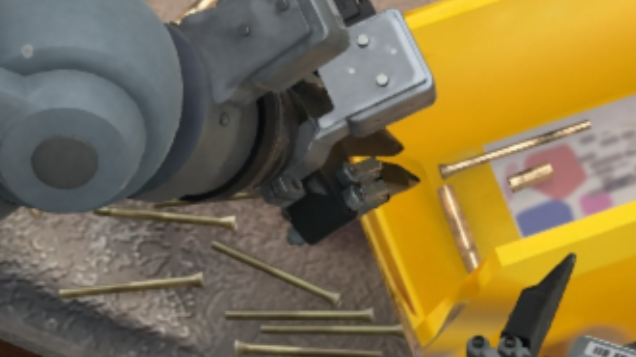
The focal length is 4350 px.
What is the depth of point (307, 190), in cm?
189.5
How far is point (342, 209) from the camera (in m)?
1.898
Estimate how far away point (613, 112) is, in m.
2.099
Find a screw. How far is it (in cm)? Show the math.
Position in the image: (166, 284)
Edge pixels: (60, 290), (203, 280)
Apparent size = √((203 − 60)² + (290 − 280)²) = 143 px
Physical size ≈ 6.9 cm
Depth = focal length × physical size ÷ apparent size = 4350 × 6.9 ÷ 143 = 209.9 cm
